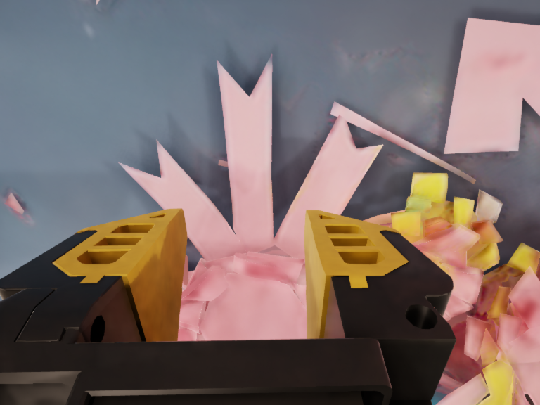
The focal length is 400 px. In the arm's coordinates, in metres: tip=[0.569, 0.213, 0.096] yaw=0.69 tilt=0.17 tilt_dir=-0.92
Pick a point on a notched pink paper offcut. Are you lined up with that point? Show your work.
Notched pink paper offcut: pixel (481, 98)
Going straight down, the gripper lands at: (252, 125)
Offset right in the image: about 0.110 m
Offset up in the image: about 0.014 m
Image right, in the arm's axes = (cos(yaw), sin(yaw)) = (cos(0.69), sin(0.69)) = (0.771, 0.637)
Image up, in the arm's axes = (-sin(yaw), cos(yaw)) = (-0.637, 0.771)
Move = offset right * image right + offset up * image up = 0.110 * (0.771, 0.637) + 0.014 * (-0.637, 0.771) = (0.076, 0.081) m
Goal = tip + move = (0.569, 0.213) + (0.076, 0.081) = (0.645, 0.294) m
Length of the move = sqrt(0.076^2 + 0.081^2) = 0.111 m
Lined up (within 0.02 m)? 0.111 >= 0.02, so no
